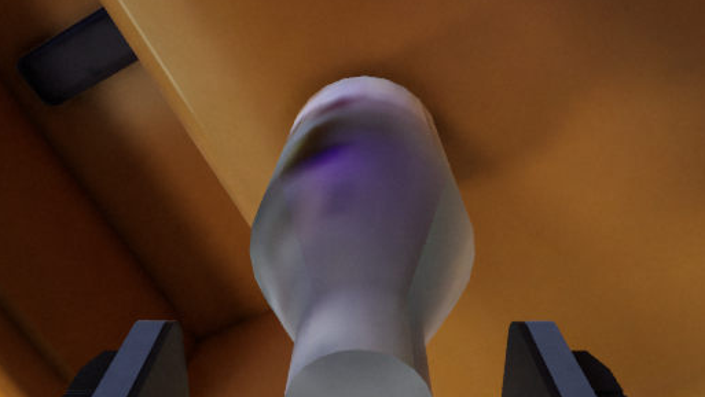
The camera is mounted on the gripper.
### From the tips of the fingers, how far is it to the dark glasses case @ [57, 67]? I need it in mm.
364 millimetres

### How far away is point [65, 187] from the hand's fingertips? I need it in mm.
383 millimetres

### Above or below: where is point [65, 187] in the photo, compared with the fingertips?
above

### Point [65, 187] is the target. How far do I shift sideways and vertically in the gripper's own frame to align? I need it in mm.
left 197 millimetres, down 88 millimetres

